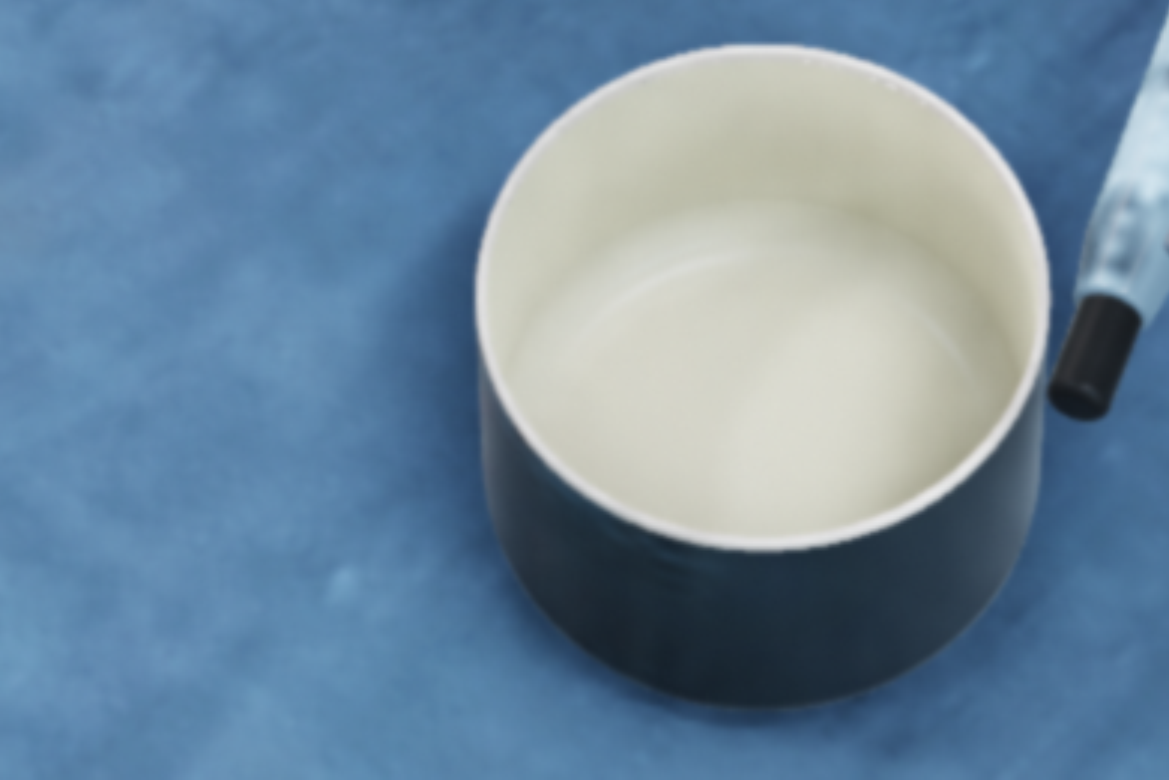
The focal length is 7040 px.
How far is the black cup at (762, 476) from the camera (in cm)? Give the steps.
True size: about 6.7 cm
Edges: (762, 44), (762, 711)
Size in pixels = 711 - 44 = 667 px
Distance = focal length * true size / size in pixels = 7040 * 6.7 / 667 = 70.7 cm
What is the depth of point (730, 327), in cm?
73.4
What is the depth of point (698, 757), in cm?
71.4
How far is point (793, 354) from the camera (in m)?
0.732
